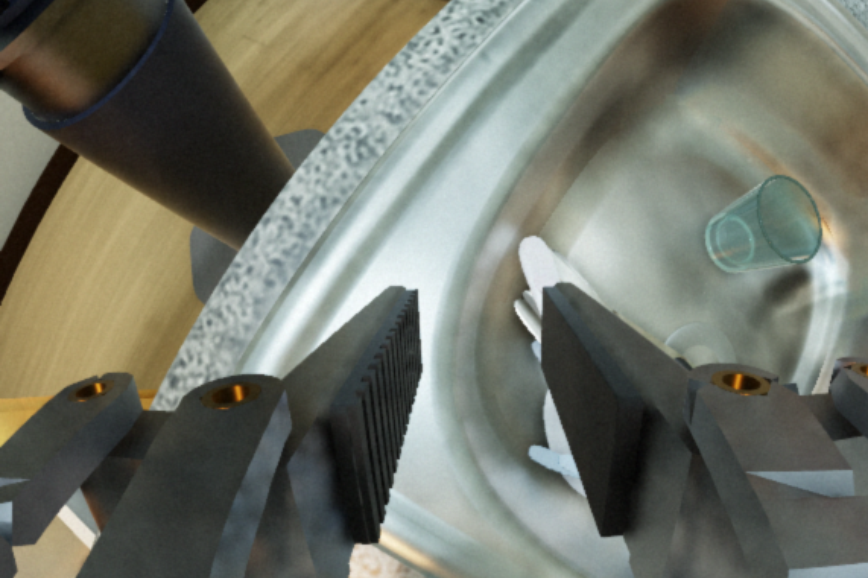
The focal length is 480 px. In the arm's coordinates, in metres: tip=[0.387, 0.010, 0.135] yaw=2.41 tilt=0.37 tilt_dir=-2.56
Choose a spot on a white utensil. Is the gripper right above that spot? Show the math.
White utensil: pixel (529, 250)
Where the gripper would land: (457, 344)
Gap right in the image: about 0.061 m
Gap up in the image: about 0.072 m
Image right, in the arm's axes = (cos(yaw), sin(yaw)) = (cos(2.41), sin(2.41)) = (-0.744, 0.668)
Image up, in the arm's axes = (-sin(yaw), cos(yaw)) = (-0.668, -0.744)
Move = gap right * image right + gap up * image up = 0.061 * (-0.744, 0.668) + 0.072 * (-0.668, -0.744) = (-0.093, -0.013) m
Target = tip + move = (0.387, 0.010) + (-0.093, -0.013) = (0.294, -0.003) m
Distance to move = sqrt((-0.093)^2 + (-0.013)^2) = 0.094 m
Lined up (within 0.02 m)? 0.094 >= 0.02, so no
